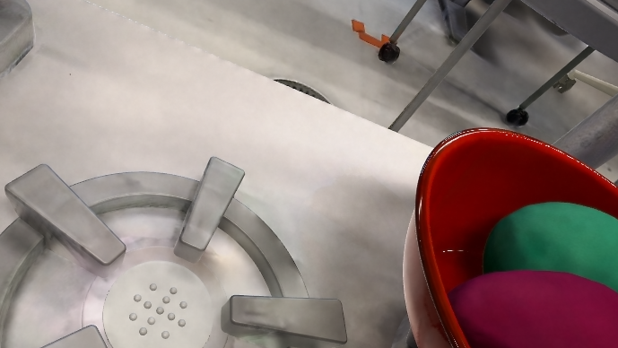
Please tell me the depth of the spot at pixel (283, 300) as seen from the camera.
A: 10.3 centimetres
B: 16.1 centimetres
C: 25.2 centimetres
B
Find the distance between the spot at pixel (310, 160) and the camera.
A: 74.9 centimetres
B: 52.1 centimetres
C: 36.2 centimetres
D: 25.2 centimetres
D
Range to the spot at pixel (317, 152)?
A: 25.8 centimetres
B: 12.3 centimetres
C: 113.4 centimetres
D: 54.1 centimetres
A
